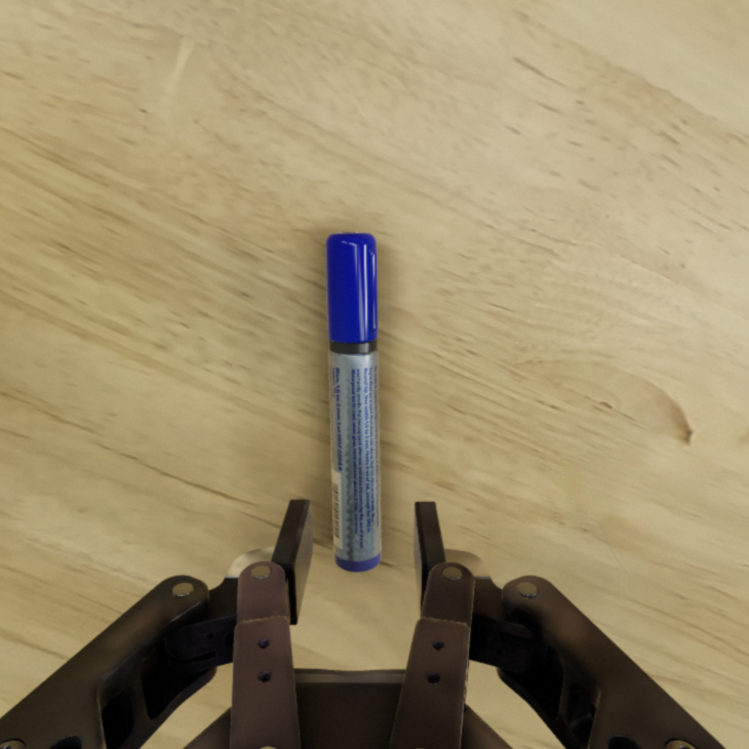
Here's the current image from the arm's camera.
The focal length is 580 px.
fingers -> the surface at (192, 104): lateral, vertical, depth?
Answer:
Left 5.6 centimeters, up 13.4 centimeters, forward 4.1 centimeters.
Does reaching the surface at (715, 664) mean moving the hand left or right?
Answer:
Right.
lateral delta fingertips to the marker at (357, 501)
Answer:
Left 0.2 centimeters.
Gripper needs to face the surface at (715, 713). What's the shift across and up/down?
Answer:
Right 16.0 centimeters, down 11.9 centimeters.
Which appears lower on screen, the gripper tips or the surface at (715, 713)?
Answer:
The surface at (715, 713).
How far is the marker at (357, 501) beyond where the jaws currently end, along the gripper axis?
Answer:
Roughly 1.6 centimeters.
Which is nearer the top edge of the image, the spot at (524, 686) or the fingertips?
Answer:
The fingertips.
